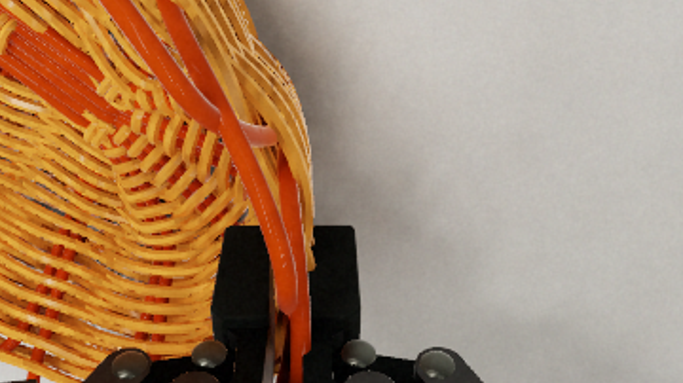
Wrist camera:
The spot at pixel column 420, row 118 lies at roughly 5 inches from the camera.
The range from the camera to the spot at pixel column 154, row 258 is 6 inches.
Measured from the camera, the closer of the spot at pixel column 29, row 167 and the spot at pixel column 332, row 279 is the spot at pixel column 332, row 279.
